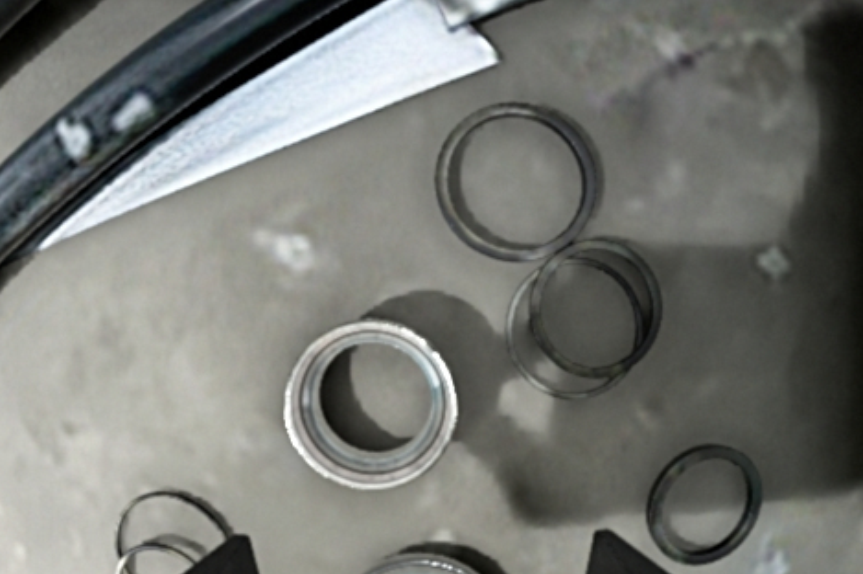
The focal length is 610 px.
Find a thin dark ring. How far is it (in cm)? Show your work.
Location: (514, 111)
Edge pixels: (434, 182), (596, 182)
Apparent size = 596 − 434 = 162 px
Physical size ≈ 4.3 cm
Distance from the camera = focal length × physical size / apparent size = 610 × 4.3 / 162 = 16.2 cm
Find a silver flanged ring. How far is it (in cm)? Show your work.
Location: (313, 451)
Edge pixels: (283, 405), (457, 405)
Apparent size = 457 − 283 = 174 px
Physical size ≈ 4.2 cm
Distance from the camera = focal length × physical size / apparent size = 610 × 4.2 / 174 = 14.7 cm
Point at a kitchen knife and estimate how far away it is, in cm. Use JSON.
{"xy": [328, 70], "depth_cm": 15.4}
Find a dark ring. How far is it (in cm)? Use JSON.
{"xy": [667, 473], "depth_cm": 15.7}
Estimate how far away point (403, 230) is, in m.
0.159
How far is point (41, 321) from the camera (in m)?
0.156
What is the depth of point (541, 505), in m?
0.161
